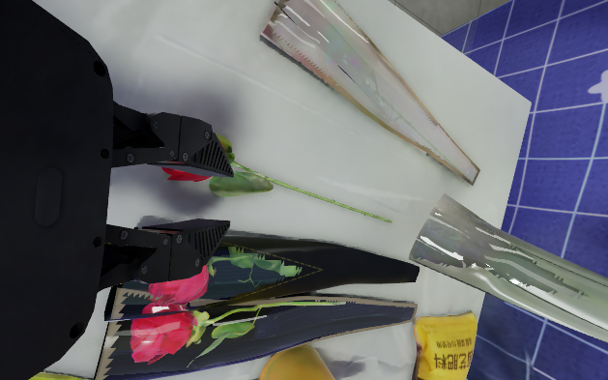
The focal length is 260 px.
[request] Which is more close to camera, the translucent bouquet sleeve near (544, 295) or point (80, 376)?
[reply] point (80, 376)
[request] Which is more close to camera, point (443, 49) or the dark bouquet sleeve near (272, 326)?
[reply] dark bouquet sleeve near (272, 326)
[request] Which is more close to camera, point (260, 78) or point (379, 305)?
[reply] point (260, 78)
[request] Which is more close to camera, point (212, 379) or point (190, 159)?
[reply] point (190, 159)
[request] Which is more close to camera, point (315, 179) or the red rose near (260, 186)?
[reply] red rose near (260, 186)
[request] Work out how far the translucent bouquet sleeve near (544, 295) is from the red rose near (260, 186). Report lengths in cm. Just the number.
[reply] 37.8
